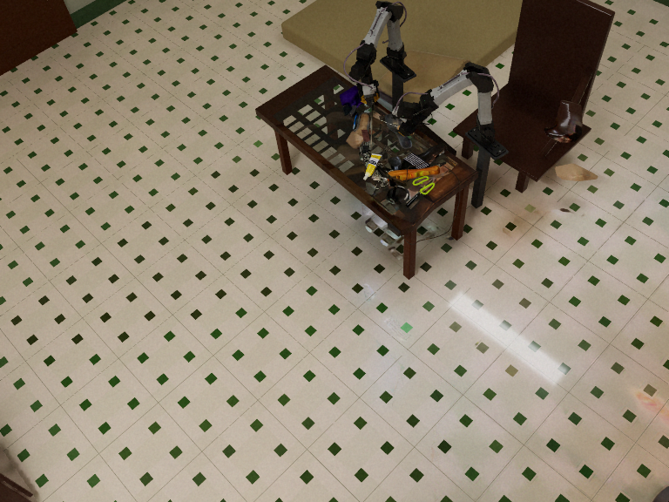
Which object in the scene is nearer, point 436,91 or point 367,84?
point 436,91

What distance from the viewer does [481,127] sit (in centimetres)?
299.8

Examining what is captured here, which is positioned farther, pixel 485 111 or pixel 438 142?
pixel 438 142

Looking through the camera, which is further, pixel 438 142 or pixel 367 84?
pixel 438 142

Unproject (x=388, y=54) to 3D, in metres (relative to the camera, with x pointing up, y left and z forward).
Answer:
(0.986, -0.273, 3.365)

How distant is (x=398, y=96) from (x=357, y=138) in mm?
565

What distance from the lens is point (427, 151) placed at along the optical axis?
308.8 centimetres

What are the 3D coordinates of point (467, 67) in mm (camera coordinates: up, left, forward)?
(760, -551, 2779)

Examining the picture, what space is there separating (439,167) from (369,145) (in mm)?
363

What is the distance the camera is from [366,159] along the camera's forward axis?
310.7cm

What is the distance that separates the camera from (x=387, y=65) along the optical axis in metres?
3.481

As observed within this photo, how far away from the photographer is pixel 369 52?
3.055 m

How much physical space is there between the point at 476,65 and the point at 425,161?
1.576 ft

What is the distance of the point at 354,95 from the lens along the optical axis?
10.936 ft

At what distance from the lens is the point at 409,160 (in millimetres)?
3065

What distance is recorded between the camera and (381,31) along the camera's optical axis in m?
3.082

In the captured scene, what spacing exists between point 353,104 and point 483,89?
28.70 inches
